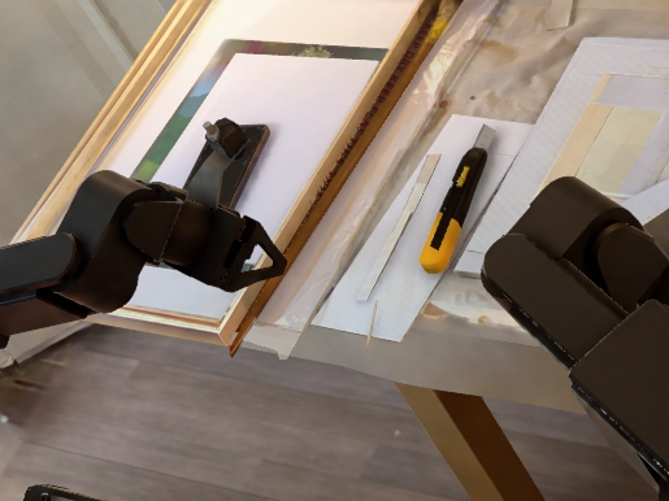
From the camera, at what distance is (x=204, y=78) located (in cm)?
224.8

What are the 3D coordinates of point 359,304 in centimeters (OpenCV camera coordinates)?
(2.4, 5.2, 193.3)

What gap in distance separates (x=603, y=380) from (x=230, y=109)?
3.052 ft

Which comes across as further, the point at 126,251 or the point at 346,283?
the point at 346,283

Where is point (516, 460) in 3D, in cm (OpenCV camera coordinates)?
(23.7, 27.4, 262.7)

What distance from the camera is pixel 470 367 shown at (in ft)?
6.355

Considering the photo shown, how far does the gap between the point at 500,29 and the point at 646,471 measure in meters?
0.860

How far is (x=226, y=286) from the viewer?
1747 millimetres

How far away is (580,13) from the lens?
2081mm

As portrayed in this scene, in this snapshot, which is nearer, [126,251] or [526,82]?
[126,251]

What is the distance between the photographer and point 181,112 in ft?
7.295

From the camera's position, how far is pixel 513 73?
2063mm

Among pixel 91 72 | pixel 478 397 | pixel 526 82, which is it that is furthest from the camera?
pixel 91 72

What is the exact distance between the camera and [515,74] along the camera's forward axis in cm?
206.1

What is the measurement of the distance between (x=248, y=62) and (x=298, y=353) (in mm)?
345

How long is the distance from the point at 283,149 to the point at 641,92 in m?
0.386

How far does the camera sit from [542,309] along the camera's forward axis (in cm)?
143.0

